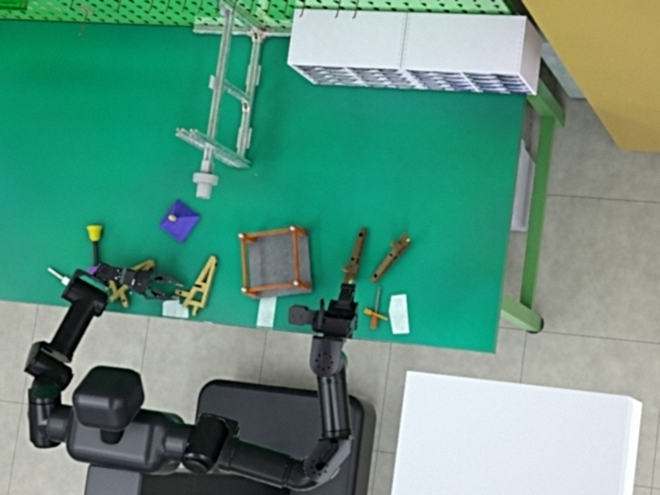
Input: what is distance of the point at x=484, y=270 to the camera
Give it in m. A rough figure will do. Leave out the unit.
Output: 4.2
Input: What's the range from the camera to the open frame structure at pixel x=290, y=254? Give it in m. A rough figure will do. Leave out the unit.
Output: 4.4
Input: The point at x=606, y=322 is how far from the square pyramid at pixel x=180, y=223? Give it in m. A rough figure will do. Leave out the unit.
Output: 1.4
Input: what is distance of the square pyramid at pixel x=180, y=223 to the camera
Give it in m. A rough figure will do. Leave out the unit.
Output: 4.5
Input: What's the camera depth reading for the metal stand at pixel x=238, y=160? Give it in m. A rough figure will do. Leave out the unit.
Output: 4.4
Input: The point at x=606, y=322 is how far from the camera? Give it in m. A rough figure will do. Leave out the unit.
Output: 4.9
